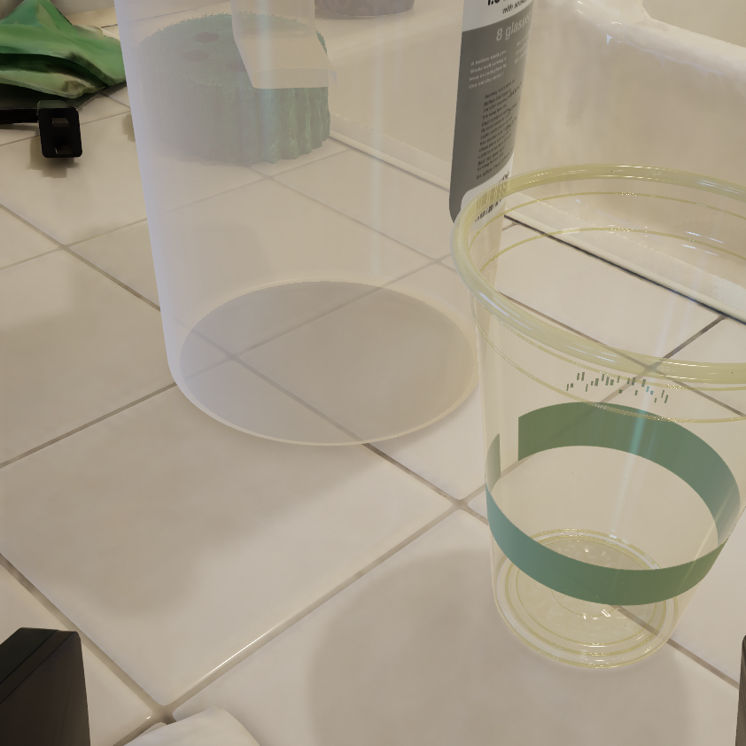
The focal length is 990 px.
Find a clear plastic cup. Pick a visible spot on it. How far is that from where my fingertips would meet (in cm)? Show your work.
Where the fingertips would meet: at (415, 656), depth ≈ 14.3 cm
Clear plastic cup: at (664, 341), depth ≈ 26.8 cm
Ahead = object depth − fingertip depth = 26.8 − 14.3 = 12.5 cm
Right of the fingertips ≈ 6.3 cm
Down from the fingertips ≈ -6.0 cm
Straight-line distance = √(ahead² + right² + down²) = √(12.5² + 6.3² + (-6.0)²) = 15.2 cm
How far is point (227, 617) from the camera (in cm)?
27.0
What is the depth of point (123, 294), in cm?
39.3
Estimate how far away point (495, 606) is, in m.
0.28
